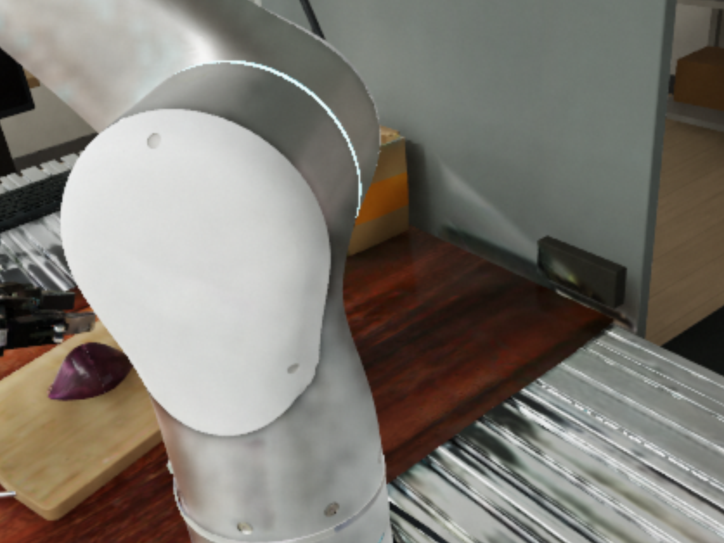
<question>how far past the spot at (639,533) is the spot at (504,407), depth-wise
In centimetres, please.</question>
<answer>15.8</answer>
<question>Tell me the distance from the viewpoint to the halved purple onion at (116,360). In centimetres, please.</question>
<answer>92.0</answer>
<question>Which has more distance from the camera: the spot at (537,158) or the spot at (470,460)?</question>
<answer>spot at (537,158)</answer>
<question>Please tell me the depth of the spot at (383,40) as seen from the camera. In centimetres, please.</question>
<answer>115.7</answer>
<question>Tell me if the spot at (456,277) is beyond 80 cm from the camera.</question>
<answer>Yes.</answer>
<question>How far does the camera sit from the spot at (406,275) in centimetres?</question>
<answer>109.7</answer>
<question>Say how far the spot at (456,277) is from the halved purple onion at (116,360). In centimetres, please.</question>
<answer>43.3</answer>
